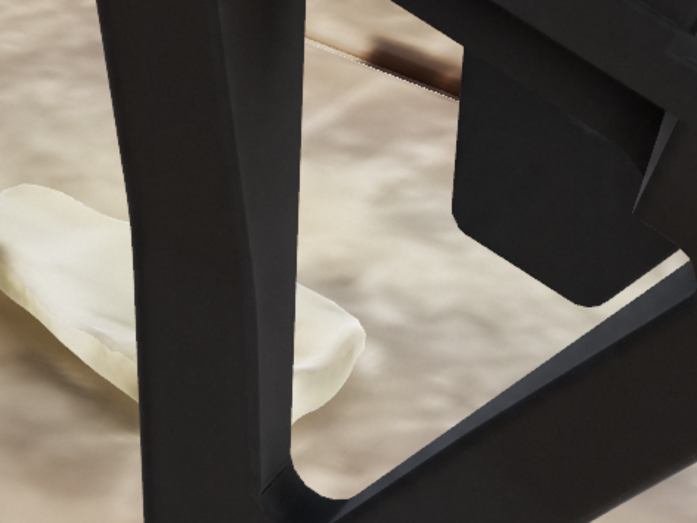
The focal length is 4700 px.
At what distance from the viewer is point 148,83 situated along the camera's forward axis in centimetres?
30.8

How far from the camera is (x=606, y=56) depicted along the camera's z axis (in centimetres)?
28.3

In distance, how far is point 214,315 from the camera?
1.051 feet

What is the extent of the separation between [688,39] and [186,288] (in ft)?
0.173

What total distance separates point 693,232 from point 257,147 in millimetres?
36

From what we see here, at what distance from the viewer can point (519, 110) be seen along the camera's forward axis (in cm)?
38.6

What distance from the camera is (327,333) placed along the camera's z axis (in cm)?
51.0

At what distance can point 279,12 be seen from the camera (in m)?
0.310

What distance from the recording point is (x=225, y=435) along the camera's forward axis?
32.6 cm

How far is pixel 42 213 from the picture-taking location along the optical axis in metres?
0.532

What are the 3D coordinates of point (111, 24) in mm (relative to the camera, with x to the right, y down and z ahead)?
(-15, -15, 306)

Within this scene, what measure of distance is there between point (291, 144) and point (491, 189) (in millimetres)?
74

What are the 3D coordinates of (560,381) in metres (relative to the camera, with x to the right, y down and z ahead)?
(0.014, 0.008, 0.306)

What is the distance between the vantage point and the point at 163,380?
12.84 inches

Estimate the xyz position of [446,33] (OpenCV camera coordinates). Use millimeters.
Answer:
(6, -14, 299)
